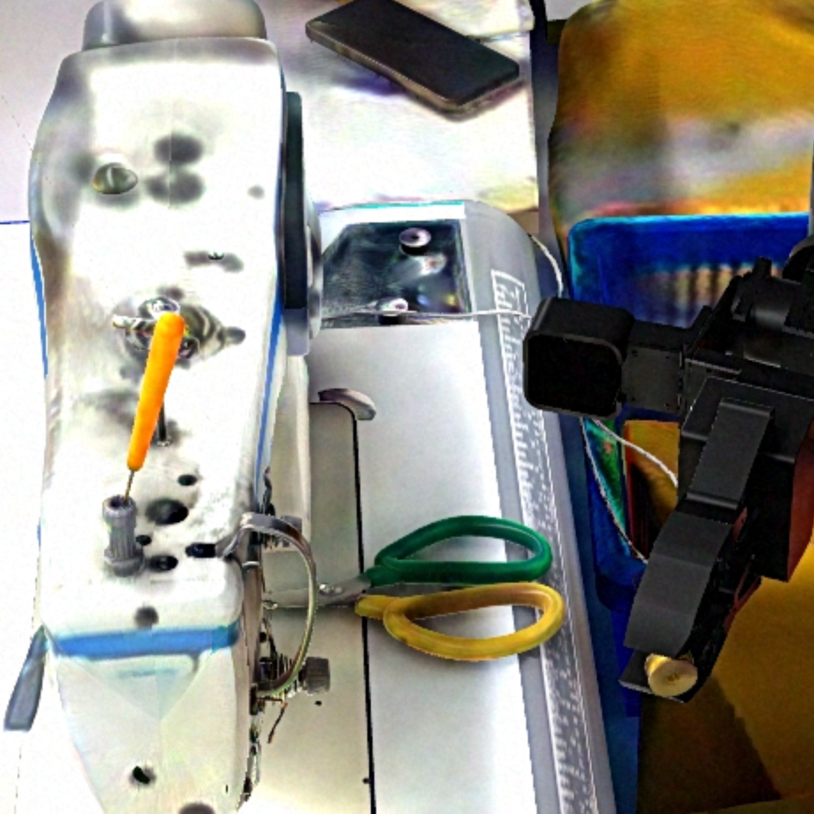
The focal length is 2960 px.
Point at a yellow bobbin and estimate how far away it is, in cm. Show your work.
Location: (675, 678)
Opposite edges: (646, 675), (697, 672)
Size in the image = √((697 - 646)² + (675 - 672)²) = 51 px
Physical size ≈ 2.1 cm
Distance from the camera = focal length × physical size / size in the image = 2960 × 2.1 / 51 = 121.9 cm
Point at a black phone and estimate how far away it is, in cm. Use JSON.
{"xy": [447, 55], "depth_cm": 208.4}
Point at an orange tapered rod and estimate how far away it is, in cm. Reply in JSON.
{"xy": [170, 322], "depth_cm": 121.7}
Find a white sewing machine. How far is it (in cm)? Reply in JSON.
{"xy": [150, 219], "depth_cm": 150.9}
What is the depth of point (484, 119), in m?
2.037
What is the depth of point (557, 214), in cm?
238.6
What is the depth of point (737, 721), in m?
1.884
